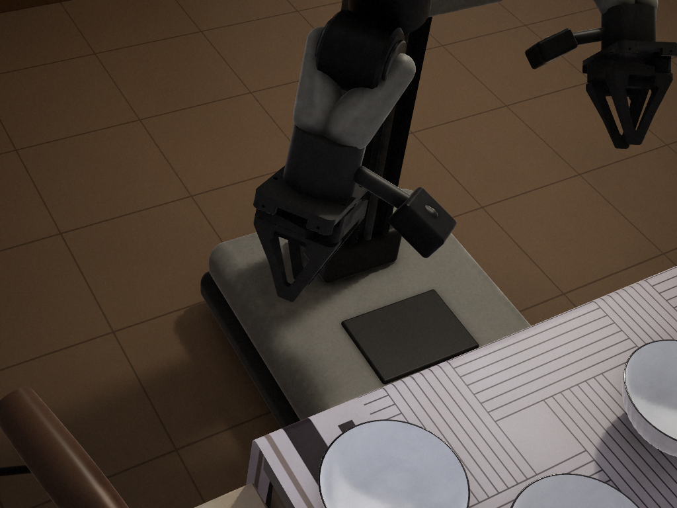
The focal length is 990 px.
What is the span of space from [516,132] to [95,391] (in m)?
1.276

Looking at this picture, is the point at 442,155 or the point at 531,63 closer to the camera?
the point at 531,63

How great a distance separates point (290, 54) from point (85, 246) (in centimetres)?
88.0

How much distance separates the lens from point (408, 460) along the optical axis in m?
0.797

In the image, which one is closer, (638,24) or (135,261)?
(638,24)

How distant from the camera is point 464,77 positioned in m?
2.667

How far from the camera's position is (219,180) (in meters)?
2.260

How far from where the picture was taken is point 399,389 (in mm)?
880

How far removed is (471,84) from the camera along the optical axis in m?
2.646

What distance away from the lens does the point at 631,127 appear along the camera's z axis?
3.401 feet

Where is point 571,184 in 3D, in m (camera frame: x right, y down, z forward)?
(0.565, -0.168, 2.392)

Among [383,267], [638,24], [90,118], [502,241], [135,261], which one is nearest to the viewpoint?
[638,24]

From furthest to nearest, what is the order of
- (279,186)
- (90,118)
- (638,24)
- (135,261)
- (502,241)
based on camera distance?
(90,118), (502,241), (135,261), (638,24), (279,186)

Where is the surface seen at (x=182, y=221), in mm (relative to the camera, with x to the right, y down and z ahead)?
(-341, -71, 2153)

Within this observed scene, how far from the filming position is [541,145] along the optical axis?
2.489m

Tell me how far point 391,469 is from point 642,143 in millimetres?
1951

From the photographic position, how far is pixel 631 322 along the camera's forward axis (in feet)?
3.184

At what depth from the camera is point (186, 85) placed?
2503 mm

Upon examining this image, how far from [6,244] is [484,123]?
121.0cm

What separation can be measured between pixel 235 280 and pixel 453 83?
3.611 ft

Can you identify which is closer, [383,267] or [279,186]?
[279,186]

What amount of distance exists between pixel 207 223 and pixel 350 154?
4.786ft

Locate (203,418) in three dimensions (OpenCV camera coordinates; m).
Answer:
(-0.246, 0.299, 1.796)
